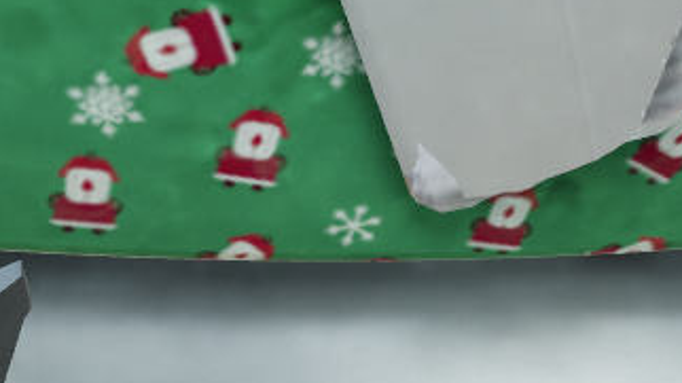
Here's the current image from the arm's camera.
Figure out whether point 625,381 lies left or right of the hand. Reply in plain English.
=> Should be right.
